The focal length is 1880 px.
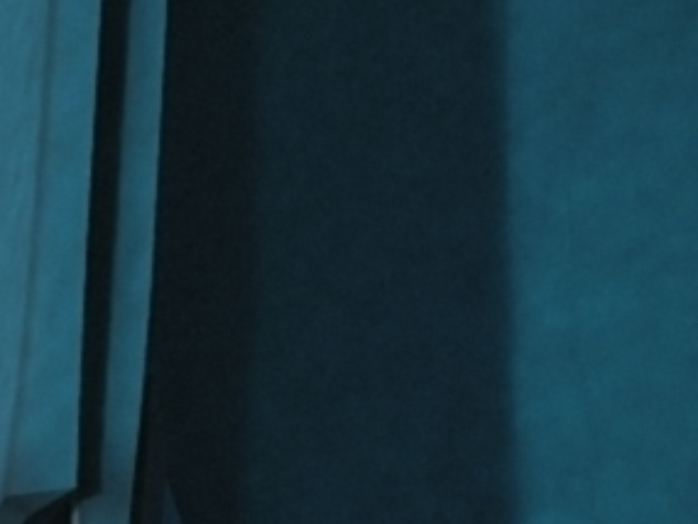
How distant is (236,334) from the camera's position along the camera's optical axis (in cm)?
17.8

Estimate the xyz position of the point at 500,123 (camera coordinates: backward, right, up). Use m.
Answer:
(-0.167, 0.013, 0.012)

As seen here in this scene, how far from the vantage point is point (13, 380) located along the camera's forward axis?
0.448ft

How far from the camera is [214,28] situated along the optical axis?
0.192 meters

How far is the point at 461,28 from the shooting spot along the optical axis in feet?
0.567

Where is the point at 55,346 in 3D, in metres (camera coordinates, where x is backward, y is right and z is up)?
(-0.132, -0.021, -0.006)

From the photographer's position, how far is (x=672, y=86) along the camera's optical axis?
15.8 cm

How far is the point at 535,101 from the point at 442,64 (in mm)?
11

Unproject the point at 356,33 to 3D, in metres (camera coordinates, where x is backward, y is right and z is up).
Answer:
(-0.180, 0.001, 0.022)

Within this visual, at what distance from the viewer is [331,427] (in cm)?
16.8

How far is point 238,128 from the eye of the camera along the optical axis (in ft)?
0.609

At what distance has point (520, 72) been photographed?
6.59 inches

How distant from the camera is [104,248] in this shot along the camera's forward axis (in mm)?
136
